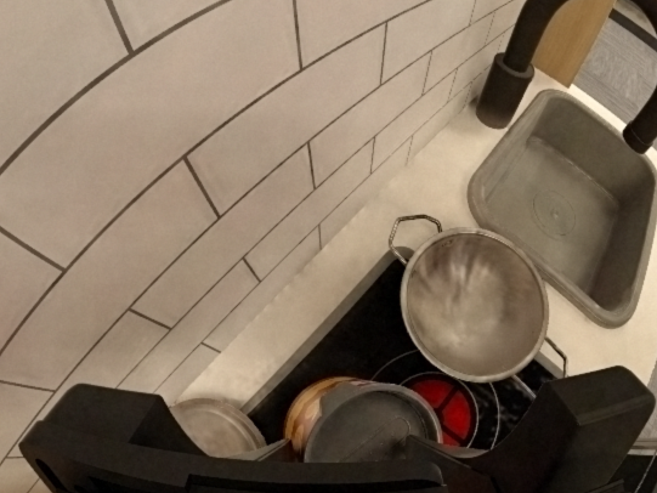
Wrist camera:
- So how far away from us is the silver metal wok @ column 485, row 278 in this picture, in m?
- approx. 0.221 m
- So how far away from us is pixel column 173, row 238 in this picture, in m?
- approx. 0.116 m
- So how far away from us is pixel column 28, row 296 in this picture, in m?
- approx. 0.074 m
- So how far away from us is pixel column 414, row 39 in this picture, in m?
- approx. 0.153 m
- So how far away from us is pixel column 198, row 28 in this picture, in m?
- approx. 0.071 m
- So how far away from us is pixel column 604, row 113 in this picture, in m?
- approx. 0.311 m
